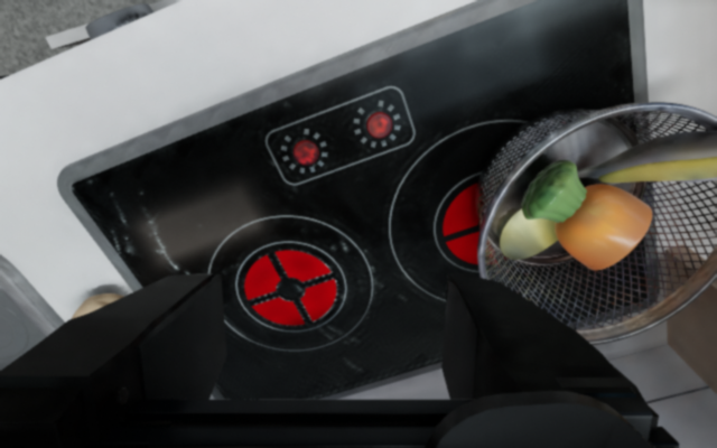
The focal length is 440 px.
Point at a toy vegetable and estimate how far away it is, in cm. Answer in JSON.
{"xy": [580, 211], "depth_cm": 18.9}
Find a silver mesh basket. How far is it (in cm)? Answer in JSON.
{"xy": [503, 186], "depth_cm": 16.1}
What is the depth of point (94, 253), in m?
0.232
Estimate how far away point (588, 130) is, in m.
0.204
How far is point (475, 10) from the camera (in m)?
0.181
